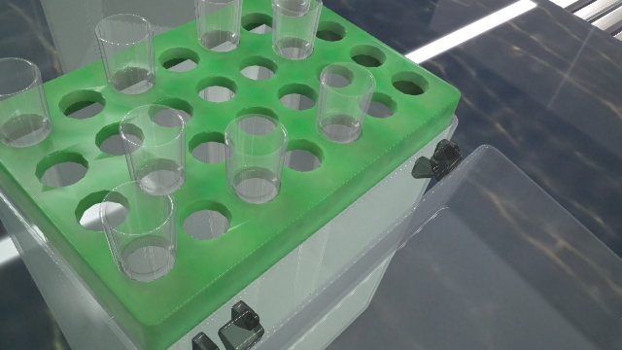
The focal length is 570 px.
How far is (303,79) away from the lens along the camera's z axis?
17.8 centimetres

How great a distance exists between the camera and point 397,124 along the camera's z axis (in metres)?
0.169

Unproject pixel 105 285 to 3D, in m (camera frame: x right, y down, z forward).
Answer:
(-0.044, 0.024, 0.124)

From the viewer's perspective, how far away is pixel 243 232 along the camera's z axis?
0.447 feet

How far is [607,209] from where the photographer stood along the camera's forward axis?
347mm

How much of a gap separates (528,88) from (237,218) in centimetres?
33.8

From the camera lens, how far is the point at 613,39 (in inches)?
18.85

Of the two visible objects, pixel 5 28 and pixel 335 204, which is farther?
pixel 5 28

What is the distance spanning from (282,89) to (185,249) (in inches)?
2.52

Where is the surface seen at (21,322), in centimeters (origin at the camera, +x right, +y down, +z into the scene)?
(-13.0, 6.6, 25.7)

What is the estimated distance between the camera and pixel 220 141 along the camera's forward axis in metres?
0.160

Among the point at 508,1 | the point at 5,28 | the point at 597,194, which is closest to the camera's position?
the point at 597,194

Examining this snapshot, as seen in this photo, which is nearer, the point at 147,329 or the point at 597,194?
the point at 147,329

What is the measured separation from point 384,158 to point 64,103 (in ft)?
0.299

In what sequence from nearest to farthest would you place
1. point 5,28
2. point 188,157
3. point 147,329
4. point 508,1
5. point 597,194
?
1. point 147,329
2. point 188,157
3. point 597,194
4. point 5,28
5. point 508,1

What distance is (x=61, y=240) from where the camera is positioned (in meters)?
0.133

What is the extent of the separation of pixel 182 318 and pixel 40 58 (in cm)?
31.1

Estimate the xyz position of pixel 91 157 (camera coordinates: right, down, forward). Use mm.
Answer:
(-56, -5, 147)

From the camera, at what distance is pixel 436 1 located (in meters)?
0.485

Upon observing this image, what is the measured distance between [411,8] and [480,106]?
0.401 ft

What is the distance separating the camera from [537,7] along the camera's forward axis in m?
0.499

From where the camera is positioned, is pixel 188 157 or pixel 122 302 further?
pixel 188 157
